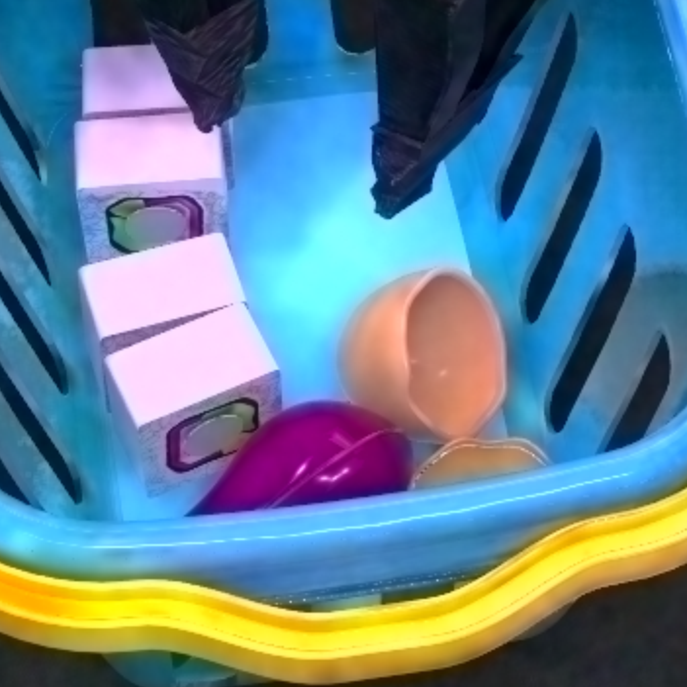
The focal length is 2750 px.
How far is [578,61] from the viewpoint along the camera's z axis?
64.6 cm

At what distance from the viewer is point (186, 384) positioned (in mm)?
645

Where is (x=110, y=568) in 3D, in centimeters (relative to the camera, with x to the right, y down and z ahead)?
(-4.4, 4.2, 52.1)

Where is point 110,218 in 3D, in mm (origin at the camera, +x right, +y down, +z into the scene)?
(-58, -31, 689)

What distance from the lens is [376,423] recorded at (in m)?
0.64

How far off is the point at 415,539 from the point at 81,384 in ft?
0.60

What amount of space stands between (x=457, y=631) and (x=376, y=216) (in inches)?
8.65

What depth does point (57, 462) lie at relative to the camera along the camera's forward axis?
2.236ft

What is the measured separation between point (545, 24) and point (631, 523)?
17.9 cm

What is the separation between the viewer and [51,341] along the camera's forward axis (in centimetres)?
67.9

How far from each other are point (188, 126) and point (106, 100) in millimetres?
23

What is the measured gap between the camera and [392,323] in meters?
0.65

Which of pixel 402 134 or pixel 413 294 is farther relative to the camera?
pixel 413 294

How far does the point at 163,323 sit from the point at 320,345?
0.05 m

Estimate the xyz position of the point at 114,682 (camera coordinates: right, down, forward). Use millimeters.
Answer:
(-54, 79, 649)

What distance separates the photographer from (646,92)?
0.60 m

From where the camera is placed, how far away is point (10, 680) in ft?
2.13

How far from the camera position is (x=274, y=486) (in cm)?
63.3

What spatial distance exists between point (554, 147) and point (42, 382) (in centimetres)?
13.6
